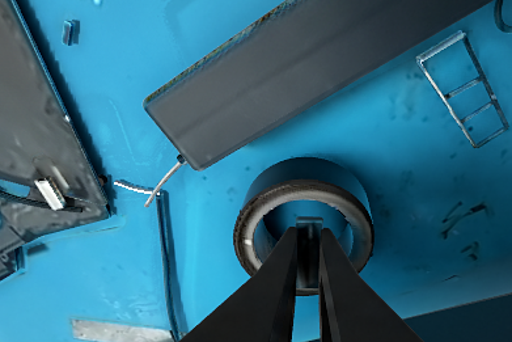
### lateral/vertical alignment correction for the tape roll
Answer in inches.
Left: 0.5 inches; up: 0.8 inches

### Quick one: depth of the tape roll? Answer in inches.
4.4 inches

